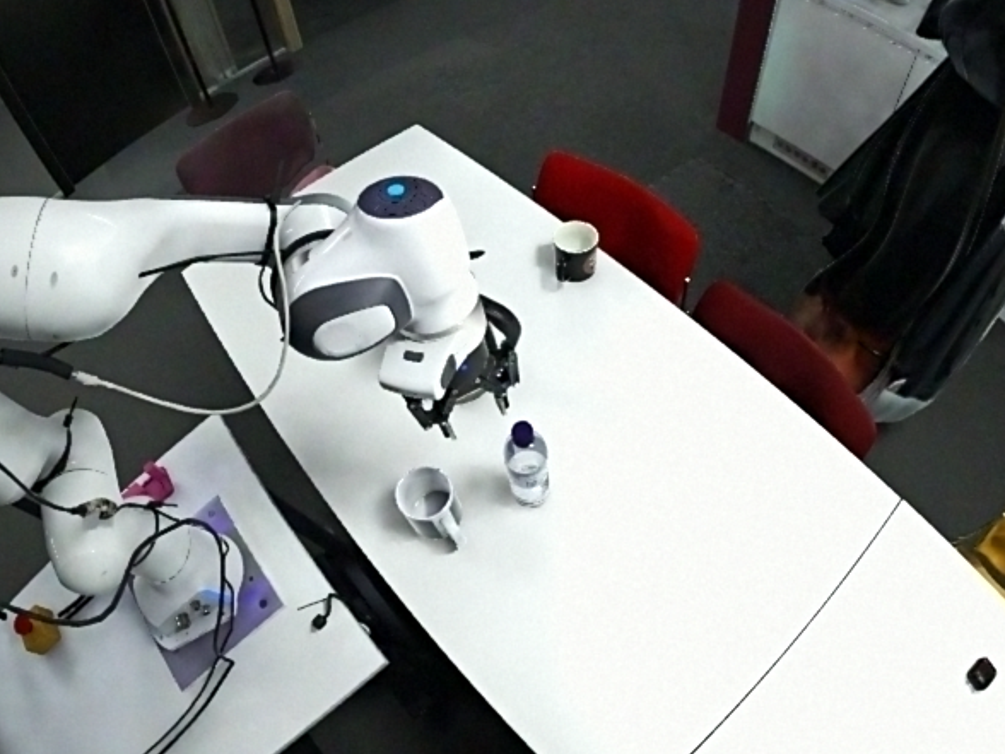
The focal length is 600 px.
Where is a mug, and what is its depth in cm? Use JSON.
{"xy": [424, 489], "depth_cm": 96.0}
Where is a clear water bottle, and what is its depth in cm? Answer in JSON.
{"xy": [523, 488], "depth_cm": 88.1}
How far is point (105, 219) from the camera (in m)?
0.328
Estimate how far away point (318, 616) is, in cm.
83.2
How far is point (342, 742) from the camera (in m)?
1.411
